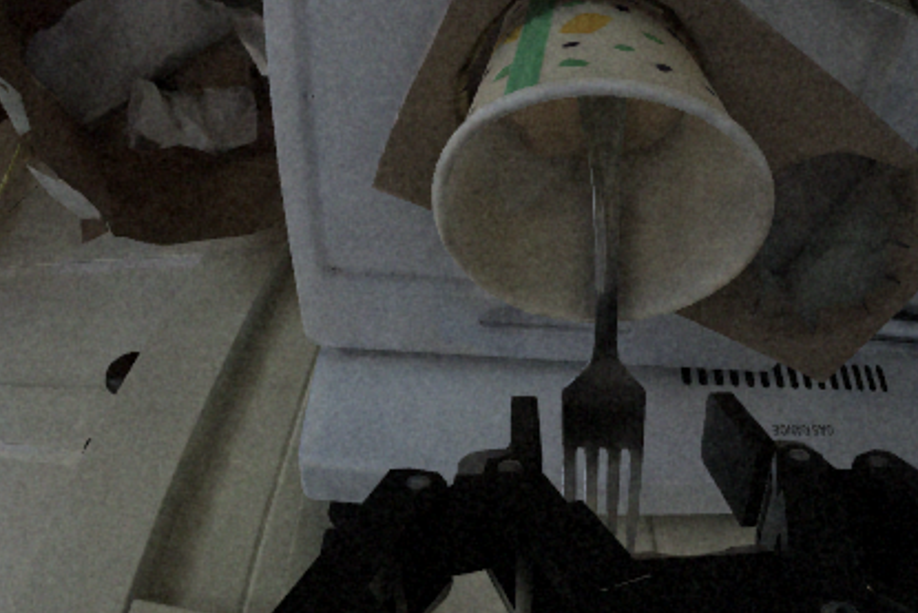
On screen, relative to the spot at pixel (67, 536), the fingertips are higher.
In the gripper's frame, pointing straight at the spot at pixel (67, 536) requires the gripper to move down.
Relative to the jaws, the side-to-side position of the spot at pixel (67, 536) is 12.5 inches left.
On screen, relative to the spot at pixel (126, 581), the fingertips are higher.
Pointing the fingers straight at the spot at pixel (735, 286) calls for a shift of 2.2 inches right and 1.1 inches up.
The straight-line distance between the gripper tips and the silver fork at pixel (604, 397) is 0.8 inches.
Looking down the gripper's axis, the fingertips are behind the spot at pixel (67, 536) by 3.9 inches.
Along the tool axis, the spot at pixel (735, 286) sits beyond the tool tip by 2.4 inches.
